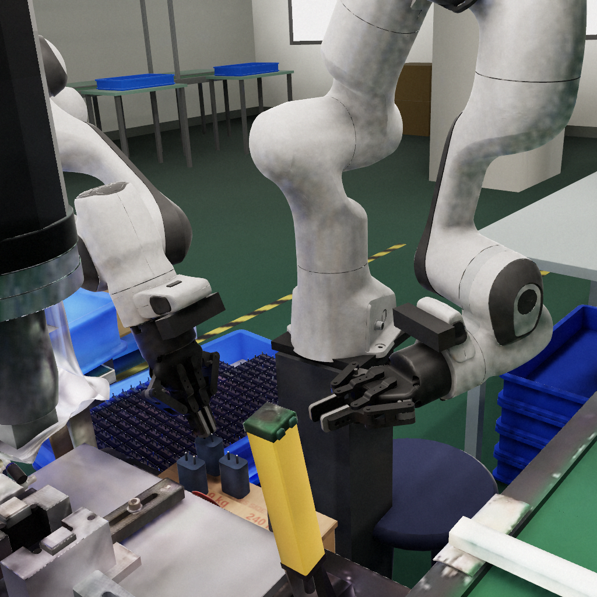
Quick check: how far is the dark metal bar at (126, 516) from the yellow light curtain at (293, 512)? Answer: 24.1 cm
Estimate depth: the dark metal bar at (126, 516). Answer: 73.4 cm
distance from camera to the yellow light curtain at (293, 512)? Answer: 58.2 cm
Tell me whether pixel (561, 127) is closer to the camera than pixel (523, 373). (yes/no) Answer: yes
